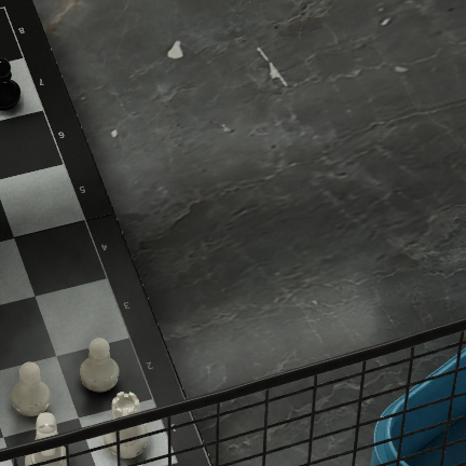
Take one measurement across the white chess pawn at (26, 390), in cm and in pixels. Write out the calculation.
True span ≈ 1.5 cm
Endpoints: (10, 398), (44, 383)
Apparent span = sqrt((44 - 10)^2 + (398 - 383)^2) = 37 px
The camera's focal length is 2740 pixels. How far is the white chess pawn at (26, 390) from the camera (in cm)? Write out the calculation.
Distance from the camera = focal length * true span / apparent span = 2740 * 1.5 / 37 = 111.1 cm
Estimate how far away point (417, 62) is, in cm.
124.9
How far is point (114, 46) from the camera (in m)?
1.256
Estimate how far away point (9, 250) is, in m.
1.164
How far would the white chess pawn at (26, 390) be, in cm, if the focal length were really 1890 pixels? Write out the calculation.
Distance from the camera = focal length * true span / apparent span = 1890 * 1.5 / 37 = 76.6 cm
